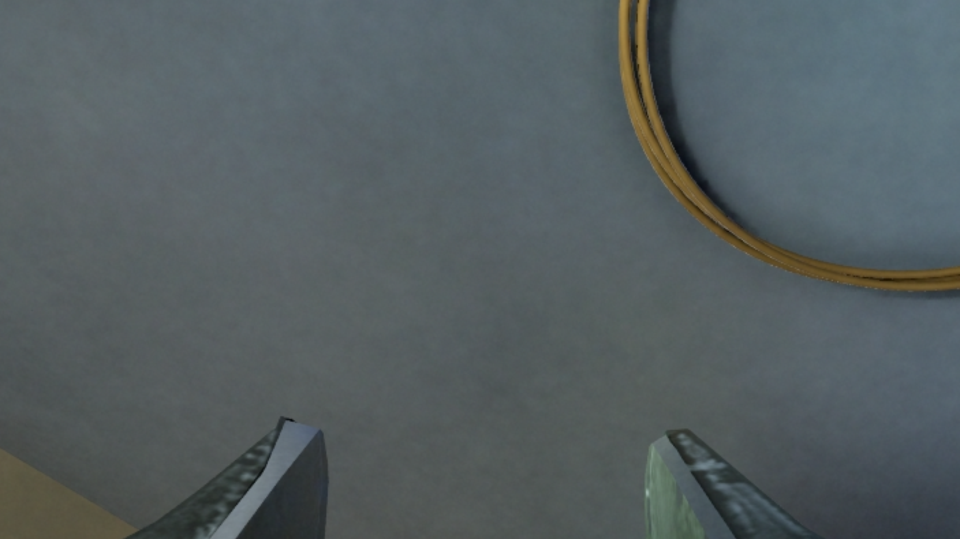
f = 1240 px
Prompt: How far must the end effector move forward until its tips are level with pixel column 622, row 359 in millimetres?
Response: 90mm

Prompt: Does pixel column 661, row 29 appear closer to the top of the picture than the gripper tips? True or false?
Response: true

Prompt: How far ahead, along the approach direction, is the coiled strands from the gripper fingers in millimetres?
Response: 91mm

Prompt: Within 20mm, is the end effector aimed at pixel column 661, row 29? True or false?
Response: false

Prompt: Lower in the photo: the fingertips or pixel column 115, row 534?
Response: pixel column 115, row 534

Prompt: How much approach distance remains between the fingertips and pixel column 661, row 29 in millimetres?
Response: 108mm

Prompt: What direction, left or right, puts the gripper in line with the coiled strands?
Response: right

